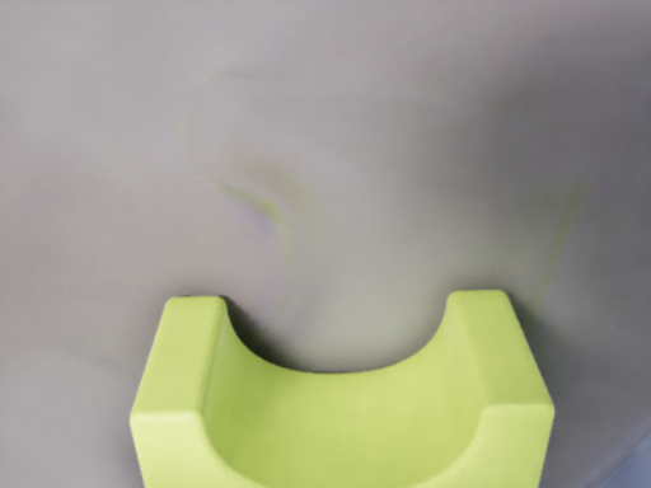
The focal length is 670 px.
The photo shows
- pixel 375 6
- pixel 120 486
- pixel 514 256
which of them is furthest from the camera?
pixel 120 486

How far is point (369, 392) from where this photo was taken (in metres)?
0.12

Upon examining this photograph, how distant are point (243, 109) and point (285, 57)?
0.01 meters

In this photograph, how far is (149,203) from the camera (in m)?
0.11

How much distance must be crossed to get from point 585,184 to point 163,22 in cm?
6.9

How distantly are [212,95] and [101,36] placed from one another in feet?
0.06

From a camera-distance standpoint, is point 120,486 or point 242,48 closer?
point 242,48

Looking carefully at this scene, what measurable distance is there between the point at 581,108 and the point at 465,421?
50 millimetres

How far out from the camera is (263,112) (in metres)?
0.10

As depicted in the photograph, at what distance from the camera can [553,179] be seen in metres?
0.10

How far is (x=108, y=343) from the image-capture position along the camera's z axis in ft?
0.40

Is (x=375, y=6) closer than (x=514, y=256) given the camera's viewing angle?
Yes

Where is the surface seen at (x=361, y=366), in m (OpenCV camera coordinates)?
(0.007, 0.023, 0.125)

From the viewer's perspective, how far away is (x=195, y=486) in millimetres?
98

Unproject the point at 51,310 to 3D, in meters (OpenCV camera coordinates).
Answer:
(-0.048, 0.012, 0.117)

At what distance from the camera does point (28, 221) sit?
4.25 inches

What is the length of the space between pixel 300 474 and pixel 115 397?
0.04 metres

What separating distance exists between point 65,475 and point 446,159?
4.04 inches

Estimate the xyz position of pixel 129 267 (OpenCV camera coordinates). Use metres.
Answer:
(-0.033, 0.004, 0.113)

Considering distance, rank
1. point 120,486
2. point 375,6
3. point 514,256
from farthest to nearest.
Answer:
1. point 120,486
2. point 514,256
3. point 375,6

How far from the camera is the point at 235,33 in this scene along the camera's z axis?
0.305 feet

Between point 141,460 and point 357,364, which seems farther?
point 357,364

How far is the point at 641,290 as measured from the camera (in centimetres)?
11.7
